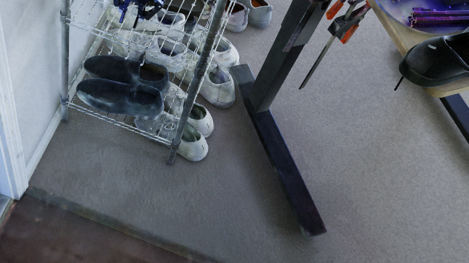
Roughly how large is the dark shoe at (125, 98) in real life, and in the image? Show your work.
Physical size ≈ 28.8 cm
Opposite edges: (75, 90), (163, 105)
Size in pixels = √((163 - 75)² + (105 - 90)²) = 89 px
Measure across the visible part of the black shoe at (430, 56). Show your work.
Physical size ≈ 9.4 cm
Opposite edges: (426, 39), (439, 85)
Size in pixels = √((439 - 426)² + (85 - 39)²) = 48 px
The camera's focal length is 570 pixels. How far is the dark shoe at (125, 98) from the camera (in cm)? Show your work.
Depth = focal length · physical size / size in pixels = 570 · 28.8 / 89 = 184.4 cm
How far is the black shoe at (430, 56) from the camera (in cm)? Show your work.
Depth = focal length · physical size / size in pixels = 570 · 9.4 / 48 = 111.6 cm
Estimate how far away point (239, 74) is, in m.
2.12
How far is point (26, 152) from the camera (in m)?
1.73
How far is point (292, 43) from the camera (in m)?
1.47
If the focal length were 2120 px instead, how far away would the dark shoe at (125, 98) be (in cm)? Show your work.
Depth = focal length · physical size / size in pixels = 2120 · 28.8 / 89 = 686.0 cm
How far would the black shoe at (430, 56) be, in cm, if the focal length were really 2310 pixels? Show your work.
Depth = focal length · physical size / size in pixels = 2310 · 9.4 / 48 = 452.4 cm
